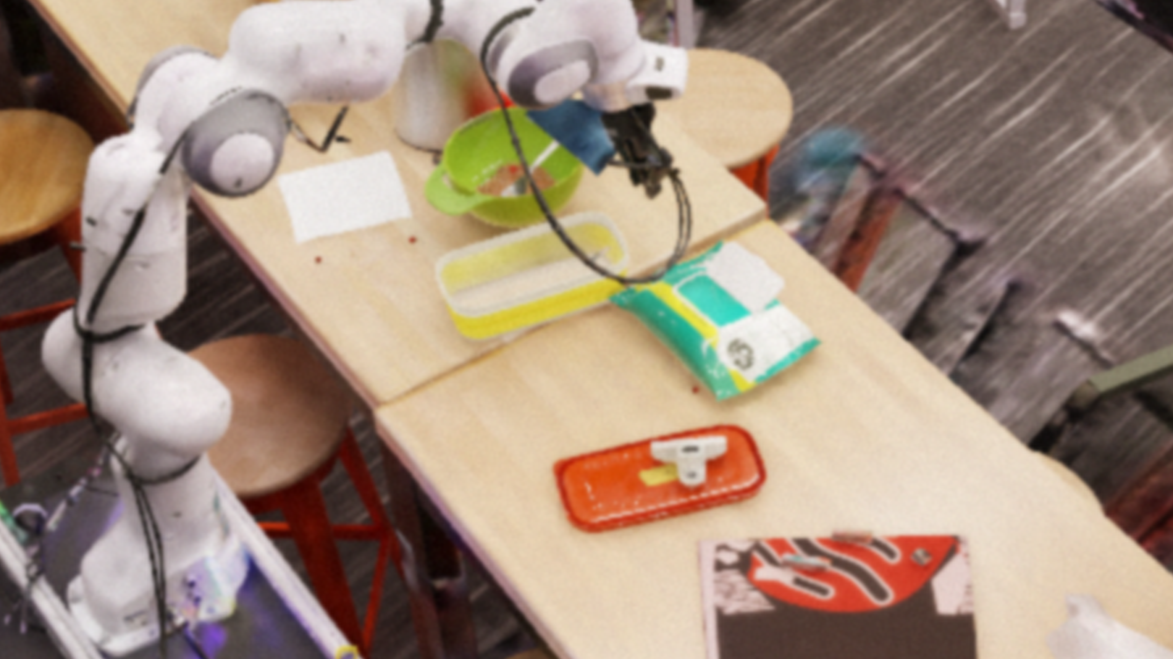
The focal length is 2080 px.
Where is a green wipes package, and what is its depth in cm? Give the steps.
Location: (730, 358)
Endpoints: (669, 349), (781, 281)
Size in the image = sqrt((781 - 669)^2 + (349 - 281)^2) = 131 px
Actual size ≈ 16.0 cm
Depth = focal length * actual size / size in the image = 2080 * 16.0 / 131 = 254.0 cm
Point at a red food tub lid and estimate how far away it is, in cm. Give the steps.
Location: (599, 497)
Endpoints: (559, 500), (760, 455)
Size in the image = sqrt((760 - 559)^2 + (500 - 455)^2) = 206 px
Actual size ≈ 24.3 cm
Depth = focal length * actual size / size in the image = 2080 * 24.3 / 206 = 245.4 cm
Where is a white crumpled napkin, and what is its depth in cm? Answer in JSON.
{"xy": [1098, 644], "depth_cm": 222.6}
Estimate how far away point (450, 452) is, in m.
2.477
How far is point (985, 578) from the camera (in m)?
2.298
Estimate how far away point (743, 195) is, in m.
2.759
